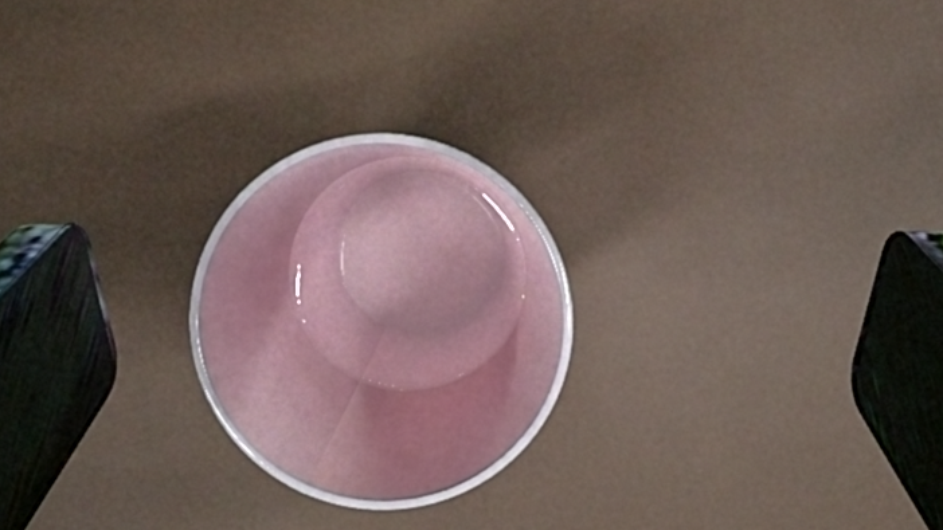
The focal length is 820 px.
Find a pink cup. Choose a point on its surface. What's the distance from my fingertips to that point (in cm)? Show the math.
Where the fingertips would meet: pixel (480, 237), depth ~ 10.4 cm
Pink cup: pixel (349, 383), depth ~ 20.9 cm
Forward = object depth - fingertip depth = 20.9 - 10.4 = 10.5 cm
Right of the fingertips ~ -3.7 cm
Down from the fingertips ~ 4.6 cm
Distance = sqrt(forward**2 + right**2 + down**2) = sqrt(10.5**2 + (-3.7)**2 + 4.6**2) = 12.0 cm
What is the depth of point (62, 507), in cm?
25.2
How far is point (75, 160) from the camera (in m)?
0.244
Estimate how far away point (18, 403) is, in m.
0.077
